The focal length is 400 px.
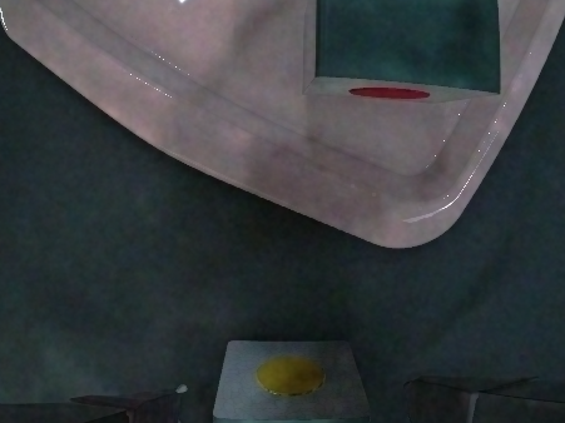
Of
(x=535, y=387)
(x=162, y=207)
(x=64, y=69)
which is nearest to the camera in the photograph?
(x=535, y=387)

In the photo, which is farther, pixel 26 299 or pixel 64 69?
pixel 26 299

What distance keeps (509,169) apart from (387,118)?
0.044 metres

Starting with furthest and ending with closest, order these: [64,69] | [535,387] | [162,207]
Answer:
[162,207]
[64,69]
[535,387]

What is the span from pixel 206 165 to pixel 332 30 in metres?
0.046

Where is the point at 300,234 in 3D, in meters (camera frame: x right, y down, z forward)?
(0.005, 0.006, 0.111)

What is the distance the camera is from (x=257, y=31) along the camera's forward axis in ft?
0.319

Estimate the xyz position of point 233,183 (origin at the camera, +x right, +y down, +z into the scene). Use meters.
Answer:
(-0.012, -0.007, 0.096)

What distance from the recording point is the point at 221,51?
0.098 metres

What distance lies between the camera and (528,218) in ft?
0.366

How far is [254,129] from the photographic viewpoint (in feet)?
0.314

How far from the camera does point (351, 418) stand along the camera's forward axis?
8.2cm

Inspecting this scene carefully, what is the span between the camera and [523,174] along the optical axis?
0.109 meters

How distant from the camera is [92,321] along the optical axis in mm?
116

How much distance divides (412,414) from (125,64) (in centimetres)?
11.0

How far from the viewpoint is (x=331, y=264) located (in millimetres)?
113

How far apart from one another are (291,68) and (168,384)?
10.6 cm

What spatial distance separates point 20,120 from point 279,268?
92 millimetres

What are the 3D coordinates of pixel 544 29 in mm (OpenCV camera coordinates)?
(74, -50, 87)

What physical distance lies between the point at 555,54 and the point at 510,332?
0.095 m

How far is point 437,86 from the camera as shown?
6.7cm

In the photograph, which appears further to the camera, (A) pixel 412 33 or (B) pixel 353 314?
(B) pixel 353 314
